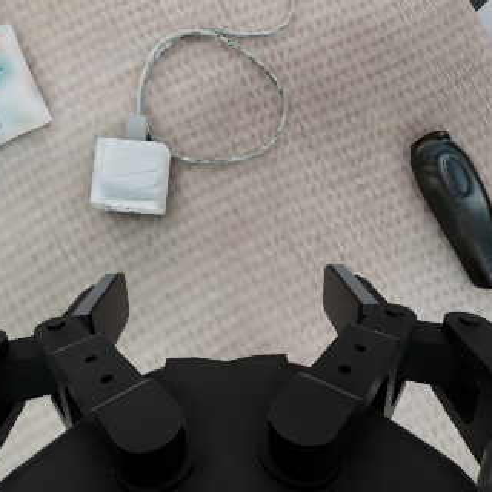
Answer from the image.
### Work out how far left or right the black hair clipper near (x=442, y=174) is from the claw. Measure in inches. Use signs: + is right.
6.3

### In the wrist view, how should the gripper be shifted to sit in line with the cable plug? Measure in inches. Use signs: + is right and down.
[-2.5, -2.5]

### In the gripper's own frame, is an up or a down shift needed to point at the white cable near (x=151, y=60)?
up

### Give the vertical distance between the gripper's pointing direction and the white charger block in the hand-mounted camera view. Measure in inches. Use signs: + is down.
-1.3

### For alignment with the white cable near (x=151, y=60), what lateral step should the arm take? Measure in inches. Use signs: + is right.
-2.2

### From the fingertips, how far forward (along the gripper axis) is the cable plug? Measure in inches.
5.3

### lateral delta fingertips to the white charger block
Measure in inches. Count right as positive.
-3.0

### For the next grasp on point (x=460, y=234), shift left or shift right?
right

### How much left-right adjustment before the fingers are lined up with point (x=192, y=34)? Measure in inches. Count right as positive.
-1.0

